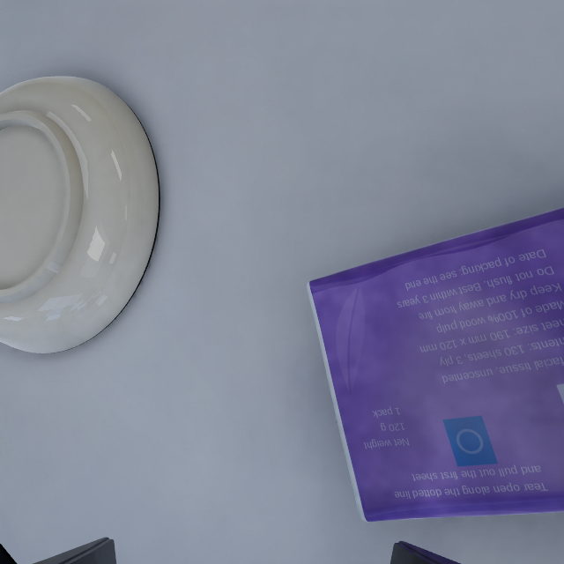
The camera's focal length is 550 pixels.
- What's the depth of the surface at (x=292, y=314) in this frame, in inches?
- 11.3 inches
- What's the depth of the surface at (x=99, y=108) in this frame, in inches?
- 12.7 inches
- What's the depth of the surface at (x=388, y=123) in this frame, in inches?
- 10.7 inches
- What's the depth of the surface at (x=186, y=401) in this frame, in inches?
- 12.2 inches
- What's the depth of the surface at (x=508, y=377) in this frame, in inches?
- 7.1 inches
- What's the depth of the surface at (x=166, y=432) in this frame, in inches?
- 12.4 inches
